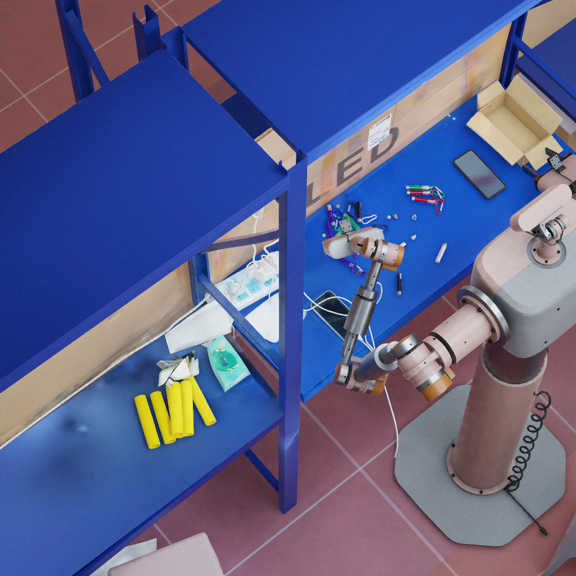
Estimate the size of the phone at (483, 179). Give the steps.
Actual size ~ 16.1 cm
Edges: (460, 154), (497, 194)
Size in pixels = sqrt((497 - 460)**2 + (194 - 154)**2) = 54 px
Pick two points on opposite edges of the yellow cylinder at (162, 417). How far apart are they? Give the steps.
Actual size ~ 14.4 cm
Edges: (154, 391), (170, 443)
Size in pixels = sqrt((170 - 154)**2 + (443 - 391)**2) = 54 px
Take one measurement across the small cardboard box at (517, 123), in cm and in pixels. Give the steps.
Actual size ~ 19.9 cm
Edges: (494, 148), (542, 99)
Size in pixels = sqrt((542 - 494)**2 + (148 - 99)**2) = 69 px
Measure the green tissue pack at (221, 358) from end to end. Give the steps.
Actual size ~ 12.5 cm
Edges: (211, 343), (237, 382)
Size in pixels = sqrt((237 - 211)**2 + (382 - 343)**2) = 47 px
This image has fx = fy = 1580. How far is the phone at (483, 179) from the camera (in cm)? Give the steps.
Depth = focal length * actual size / size in pixels = 1580 * 16.1 / 54 = 471.1 cm
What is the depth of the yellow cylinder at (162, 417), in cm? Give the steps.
Depth = focal length * actual size / size in pixels = 1580 * 14.4 / 54 = 421.3 cm
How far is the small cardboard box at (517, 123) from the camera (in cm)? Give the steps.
Depth = focal length * actual size / size in pixels = 1580 * 19.9 / 69 = 455.7 cm
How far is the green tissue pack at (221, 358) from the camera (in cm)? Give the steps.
Depth = focal length * actual size / size in pixels = 1580 * 12.5 / 47 = 420.2 cm
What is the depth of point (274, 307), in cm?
421.7
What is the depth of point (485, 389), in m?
4.22
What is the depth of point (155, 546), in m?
4.76
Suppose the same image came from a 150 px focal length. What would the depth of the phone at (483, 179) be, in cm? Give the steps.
Depth = focal length * actual size / size in pixels = 150 * 16.1 / 54 = 44.7 cm
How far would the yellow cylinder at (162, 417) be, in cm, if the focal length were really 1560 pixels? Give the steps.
Depth = focal length * actual size / size in pixels = 1560 * 14.4 / 54 = 416.0 cm
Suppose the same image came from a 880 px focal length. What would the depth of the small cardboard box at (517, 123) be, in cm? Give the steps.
Depth = focal length * actual size / size in pixels = 880 * 19.9 / 69 = 253.8 cm
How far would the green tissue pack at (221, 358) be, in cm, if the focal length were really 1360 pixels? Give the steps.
Depth = focal length * actual size / size in pixels = 1360 * 12.5 / 47 = 361.7 cm
